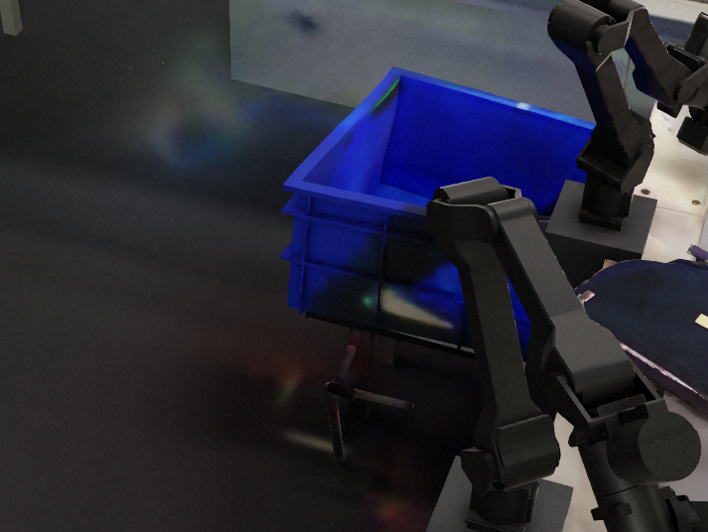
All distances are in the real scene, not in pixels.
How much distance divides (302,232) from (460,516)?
3.093 feet

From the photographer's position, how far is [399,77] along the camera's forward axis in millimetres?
2527

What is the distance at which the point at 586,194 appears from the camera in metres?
1.843

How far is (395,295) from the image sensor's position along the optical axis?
230.4 cm

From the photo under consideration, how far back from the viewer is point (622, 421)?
1.099 meters

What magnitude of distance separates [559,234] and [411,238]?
41.1 cm

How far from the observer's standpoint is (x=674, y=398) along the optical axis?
1.580 metres

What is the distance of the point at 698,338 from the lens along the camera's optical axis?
163.7 cm

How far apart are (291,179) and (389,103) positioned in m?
0.372

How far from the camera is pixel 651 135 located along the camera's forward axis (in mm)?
1790

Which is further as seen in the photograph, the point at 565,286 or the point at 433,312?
the point at 433,312

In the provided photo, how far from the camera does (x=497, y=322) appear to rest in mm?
1318

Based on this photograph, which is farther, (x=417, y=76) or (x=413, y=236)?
(x=417, y=76)

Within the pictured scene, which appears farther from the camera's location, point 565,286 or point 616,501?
point 565,286

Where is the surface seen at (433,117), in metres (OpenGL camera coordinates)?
(0.158, 0.293, -2.551)

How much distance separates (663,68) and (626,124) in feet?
0.297

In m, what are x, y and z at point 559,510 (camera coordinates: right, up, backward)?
(0.230, -0.273, -1.440)
